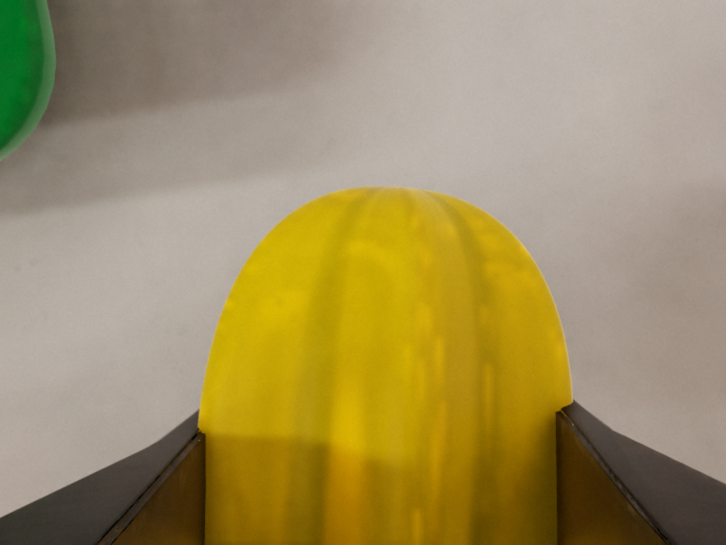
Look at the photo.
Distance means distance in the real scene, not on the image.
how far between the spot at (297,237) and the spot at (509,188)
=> 12.8 cm.
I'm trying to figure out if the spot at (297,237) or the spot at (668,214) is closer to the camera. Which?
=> The spot at (297,237).
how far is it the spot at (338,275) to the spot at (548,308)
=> 3.7 cm.
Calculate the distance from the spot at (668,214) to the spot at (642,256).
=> 1.5 cm.
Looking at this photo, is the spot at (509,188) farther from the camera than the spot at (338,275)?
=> Yes.
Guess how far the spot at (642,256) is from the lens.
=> 25.8 cm.
